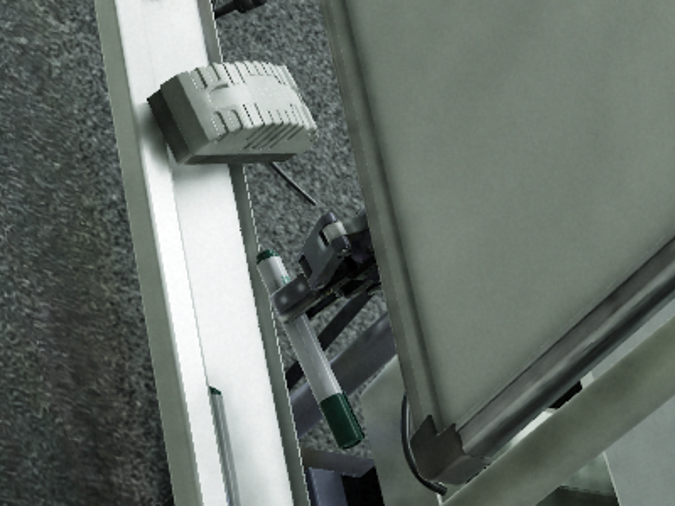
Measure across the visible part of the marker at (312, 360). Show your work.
Actual size ≈ 5.6 cm
Edge pixels: (294, 320), (329, 396)
Size in pixels = √((329 − 294)² + (396 − 320)²) = 84 px
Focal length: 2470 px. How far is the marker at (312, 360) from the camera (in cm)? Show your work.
Depth = focal length × actual size ÷ size in pixels = 2470 × 5.6 ÷ 84 = 164.7 cm
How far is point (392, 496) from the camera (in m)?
2.426
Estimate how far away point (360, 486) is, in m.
2.499
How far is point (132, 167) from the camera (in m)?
1.703
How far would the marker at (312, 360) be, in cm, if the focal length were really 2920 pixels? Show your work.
Depth = focal length × actual size ÷ size in pixels = 2920 × 5.6 ÷ 84 = 194.7 cm
